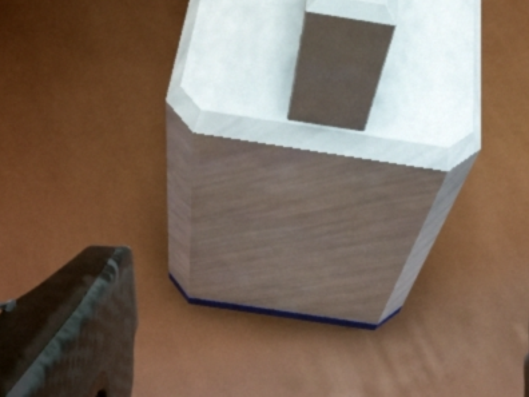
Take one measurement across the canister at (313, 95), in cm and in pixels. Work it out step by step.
True size ≈ 5.7 cm
Opposite edges: (166, 95), (480, 96)
Size in the image = √((480 − 166)² + (96 − 95)²) = 314 px
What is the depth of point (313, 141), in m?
0.165
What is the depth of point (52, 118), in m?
0.253
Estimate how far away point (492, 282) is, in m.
0.241
